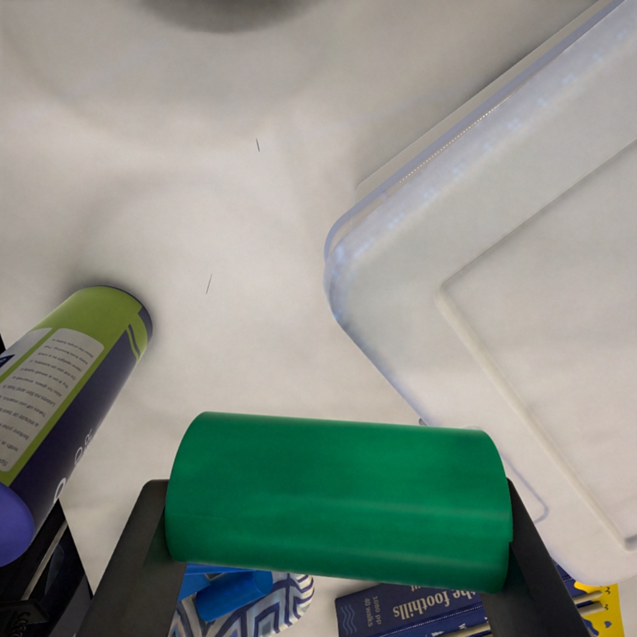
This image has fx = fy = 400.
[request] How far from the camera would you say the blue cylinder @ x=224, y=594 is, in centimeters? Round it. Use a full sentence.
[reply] The blue cylinder @ x=224, y=594 has a depth from the camera of 33 cm.
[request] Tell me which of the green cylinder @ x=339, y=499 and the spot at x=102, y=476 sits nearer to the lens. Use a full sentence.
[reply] Of the green cylinder @ x=339, y=499 and the spot at x=102, y=476, the camera is closer to the green cylinder @ x=339, y=499.
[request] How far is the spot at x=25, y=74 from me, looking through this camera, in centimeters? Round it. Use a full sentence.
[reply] Looking through the camera, the spot at x=25, y=74 is about 19 cm away.
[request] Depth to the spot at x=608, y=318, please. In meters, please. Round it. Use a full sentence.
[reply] From the lens, the spot at x=608, y=318 is about 0.12 m away.
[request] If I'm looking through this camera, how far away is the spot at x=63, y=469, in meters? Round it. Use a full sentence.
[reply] From where the picture was taken, the spot at x=63, y=469 is about 0.14 m away.
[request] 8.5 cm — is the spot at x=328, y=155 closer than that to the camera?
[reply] no
